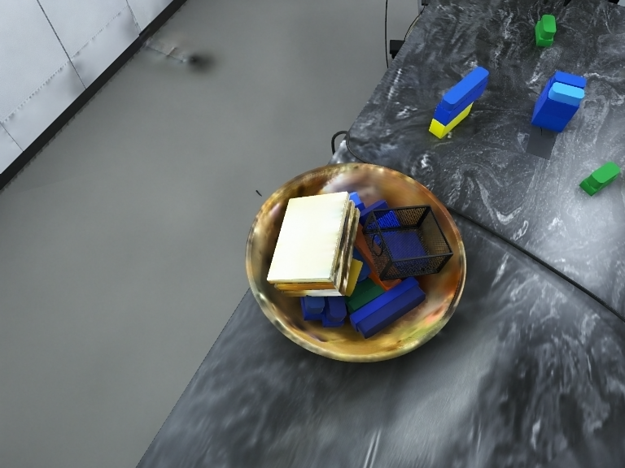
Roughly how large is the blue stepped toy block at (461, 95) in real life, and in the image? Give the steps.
Actual size ≈ 13.7 cm
Edges: (435, 119), (488, 72)
Size in pixels = √((488 - 435)² + (119 - 72)²) = 71 px
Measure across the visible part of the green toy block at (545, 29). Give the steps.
Actual size ≈ 7.2 cm
Edges: (545, 14), (545, 46)
Size in pixels = 46 - 14 = 32 px
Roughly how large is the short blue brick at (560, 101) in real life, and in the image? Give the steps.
Actual size ≈ 6.5 cm
Edges: (557, 116), (566, 84)
Size in pixels = √((566 - 557)² + (116 - 84)²) = 33 px
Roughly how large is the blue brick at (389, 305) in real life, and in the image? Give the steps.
Actual size ≈ 12.7 cm
Edges: (354, 329), (419, 287)
Size in pixels = √((419 - 354)² + (329 - 287)²) = 77 px
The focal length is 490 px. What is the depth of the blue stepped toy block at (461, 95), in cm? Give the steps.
Distance = focal length × actual size / size in pixels = 490 × 13.7 / 71 = 94.5 cm
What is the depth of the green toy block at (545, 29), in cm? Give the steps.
Distance = focal length × actual size / size in pixels = 490 × 7.2 / 32 = 110.2 cm
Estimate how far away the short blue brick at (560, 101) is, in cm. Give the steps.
Distance = focal length × actual size / size in pixels = 490 × 6.5 / 33 = 96.5 cm
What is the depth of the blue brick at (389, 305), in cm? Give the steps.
Distance = focal length × actual size / size in pixels = 490 × 12.7 / 77 = 80.8 cm
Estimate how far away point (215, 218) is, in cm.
204.2
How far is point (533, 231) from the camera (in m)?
0.916
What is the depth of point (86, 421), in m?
1.666
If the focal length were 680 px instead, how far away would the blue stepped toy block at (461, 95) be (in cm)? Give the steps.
Distance = focal length × actual size / size in pixels = 680 × 13.7 / 71 = 131.2 cm
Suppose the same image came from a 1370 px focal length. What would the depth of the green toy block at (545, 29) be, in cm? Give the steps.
Distance = focal length × actual size / size in pixels = 1370 × 7.2 / 32 = 308.2 cm
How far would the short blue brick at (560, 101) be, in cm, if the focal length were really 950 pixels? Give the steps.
Distance = focal length × actual size / size in pixels = 950 × 6.5 / 33 = 187.1 cm
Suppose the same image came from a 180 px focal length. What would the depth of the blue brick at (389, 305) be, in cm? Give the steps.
Distance = focal length × actual size / size in pixels = 180 × 12.7 / 77 = 29.7 cm
